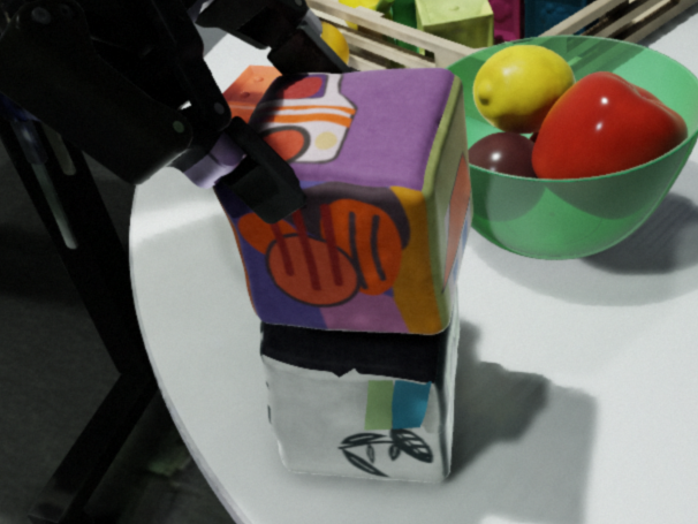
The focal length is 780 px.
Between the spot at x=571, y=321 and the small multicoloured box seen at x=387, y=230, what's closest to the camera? The small multicoloured box seen at x=387, y=230.
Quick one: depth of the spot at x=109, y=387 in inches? ~56.6 inches.
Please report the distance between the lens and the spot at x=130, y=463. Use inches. ~51.3 inches.
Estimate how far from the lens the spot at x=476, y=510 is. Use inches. ~14.0 inches.
